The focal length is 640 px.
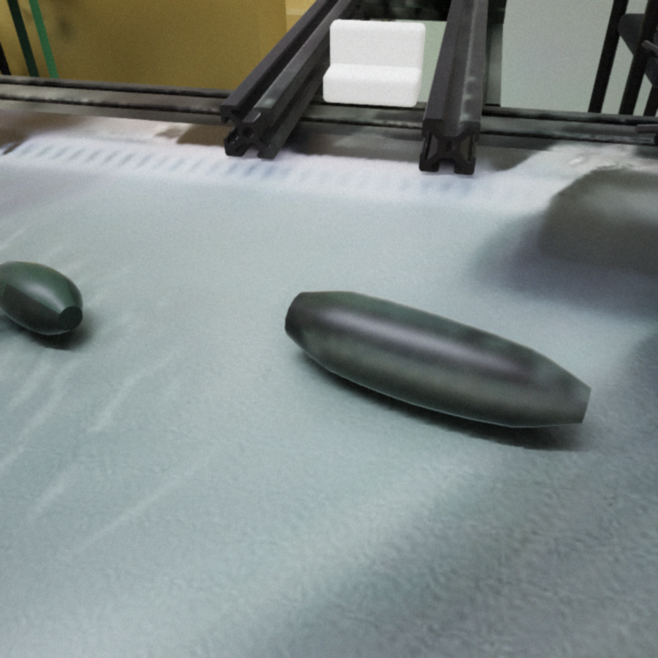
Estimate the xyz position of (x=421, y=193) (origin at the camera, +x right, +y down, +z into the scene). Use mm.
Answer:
(49, -72, 340)

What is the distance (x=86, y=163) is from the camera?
373mm

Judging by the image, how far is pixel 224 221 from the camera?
32.0 centimetres

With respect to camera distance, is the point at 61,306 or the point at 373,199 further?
the point at 373,199

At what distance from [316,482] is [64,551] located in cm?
7.4

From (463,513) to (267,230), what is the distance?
175 millimetres

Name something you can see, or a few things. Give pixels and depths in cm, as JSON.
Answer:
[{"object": "dark barrel-shaped handle", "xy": [355, 321], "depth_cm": 21.3}]

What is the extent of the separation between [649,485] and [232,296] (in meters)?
0.169

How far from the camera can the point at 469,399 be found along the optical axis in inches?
7.90

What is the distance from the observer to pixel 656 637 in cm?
16.0

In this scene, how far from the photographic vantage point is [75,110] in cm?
44.0

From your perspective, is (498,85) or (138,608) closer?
(138,608)

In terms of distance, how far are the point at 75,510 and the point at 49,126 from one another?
1.013 ft

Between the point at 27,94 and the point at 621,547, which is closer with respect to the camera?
the point at 621,547

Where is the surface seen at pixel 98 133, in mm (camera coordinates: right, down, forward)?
(-145, -123, 406)

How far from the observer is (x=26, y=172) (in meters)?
0.364

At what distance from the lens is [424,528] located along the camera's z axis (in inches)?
7.29

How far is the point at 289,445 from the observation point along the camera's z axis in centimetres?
20.9
